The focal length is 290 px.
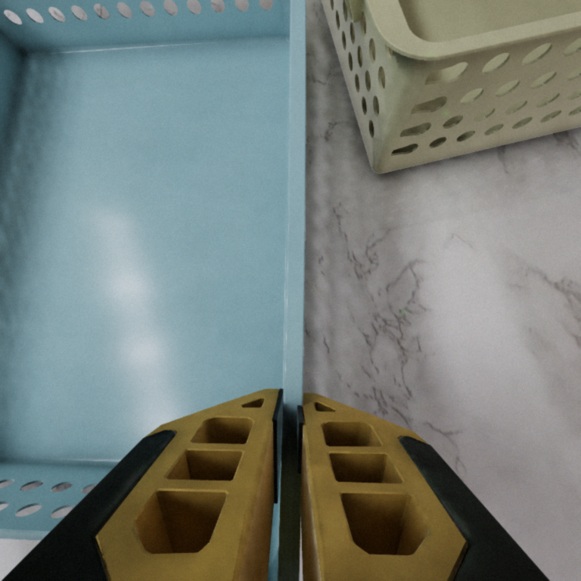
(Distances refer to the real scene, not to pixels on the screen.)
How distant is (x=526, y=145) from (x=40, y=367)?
0.32 metres

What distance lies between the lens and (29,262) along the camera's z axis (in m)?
0.18

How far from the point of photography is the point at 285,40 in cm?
19.4

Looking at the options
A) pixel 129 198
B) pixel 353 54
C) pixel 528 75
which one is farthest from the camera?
pixel 129 198

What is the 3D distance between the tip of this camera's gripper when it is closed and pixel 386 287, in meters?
0.10

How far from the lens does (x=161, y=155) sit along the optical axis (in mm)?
186

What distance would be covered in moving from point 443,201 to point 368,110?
0.07 metres

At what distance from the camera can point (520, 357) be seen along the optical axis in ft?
0.51

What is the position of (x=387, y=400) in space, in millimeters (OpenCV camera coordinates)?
(52, 59, 156)

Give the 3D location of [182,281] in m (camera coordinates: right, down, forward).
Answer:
(-0.063, -0.006, 0.171)

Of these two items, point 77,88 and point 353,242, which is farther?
point 77,88

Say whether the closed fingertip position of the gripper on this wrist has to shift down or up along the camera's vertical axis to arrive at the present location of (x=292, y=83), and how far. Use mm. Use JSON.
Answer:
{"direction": "up", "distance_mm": 102}

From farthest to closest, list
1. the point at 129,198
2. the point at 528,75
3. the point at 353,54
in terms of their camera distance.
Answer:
the point at 129,198 → the point at 353,54 → the point at 528,75

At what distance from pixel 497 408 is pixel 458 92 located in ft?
0.50

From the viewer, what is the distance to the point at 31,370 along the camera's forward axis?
0.549 feet

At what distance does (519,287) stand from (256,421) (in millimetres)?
169

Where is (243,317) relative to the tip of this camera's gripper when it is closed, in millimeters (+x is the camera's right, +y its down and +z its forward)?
(-27, -20, 70)

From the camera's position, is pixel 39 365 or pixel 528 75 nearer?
pixel 528 75

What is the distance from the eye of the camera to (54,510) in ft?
0.39

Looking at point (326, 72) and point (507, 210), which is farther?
point (326, 72)

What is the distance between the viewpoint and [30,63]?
204 mm

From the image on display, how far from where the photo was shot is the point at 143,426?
158 mm

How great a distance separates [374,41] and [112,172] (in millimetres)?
165

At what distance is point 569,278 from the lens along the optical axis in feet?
0.53

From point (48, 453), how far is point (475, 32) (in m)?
0.36

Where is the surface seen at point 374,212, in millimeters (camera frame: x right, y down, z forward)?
(51, -47, 174)

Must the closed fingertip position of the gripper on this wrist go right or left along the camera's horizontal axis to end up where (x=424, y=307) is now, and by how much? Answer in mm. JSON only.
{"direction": "right", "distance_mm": 75}
